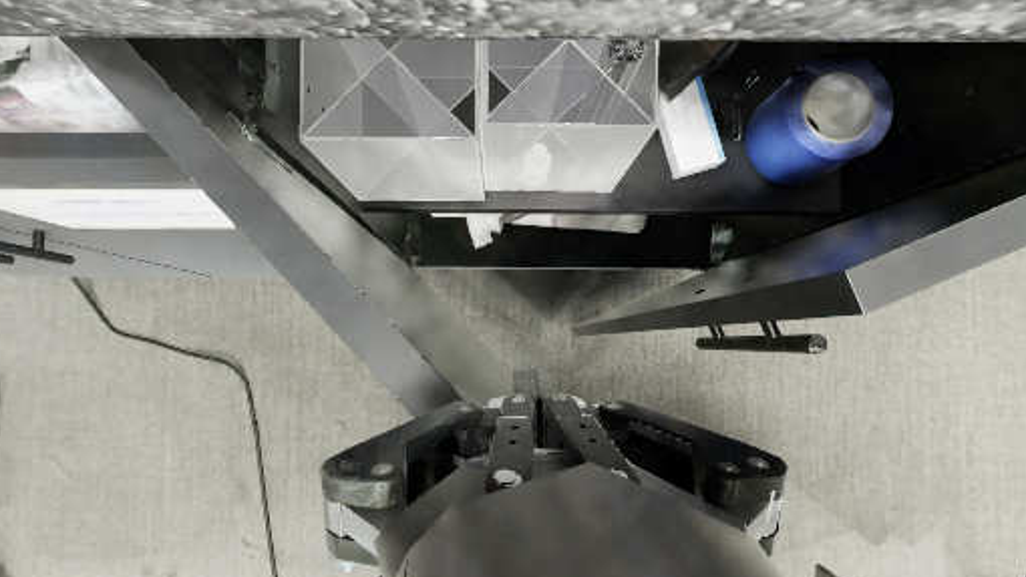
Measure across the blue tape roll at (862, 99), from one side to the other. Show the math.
Actual size ≈ 10.5 cm
Edge pixels: (793, 74), (841, 164)
Size in pixels = √((841 - 793)² + (164 - 74)²) = 102 px
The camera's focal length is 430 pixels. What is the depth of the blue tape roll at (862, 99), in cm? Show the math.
Distance from the camera = focal length × actual size / size in pixels = 430 × 10.5 / 102 = 44.3 cm
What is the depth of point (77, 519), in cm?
99.2
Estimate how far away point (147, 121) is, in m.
0.174
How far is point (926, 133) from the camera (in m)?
0.414
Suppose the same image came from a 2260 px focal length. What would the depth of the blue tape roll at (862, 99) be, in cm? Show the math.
Distance from the camera = focal length × actual size / size in pixels = 2260 × 10.5 / 102 = 232.6 cm
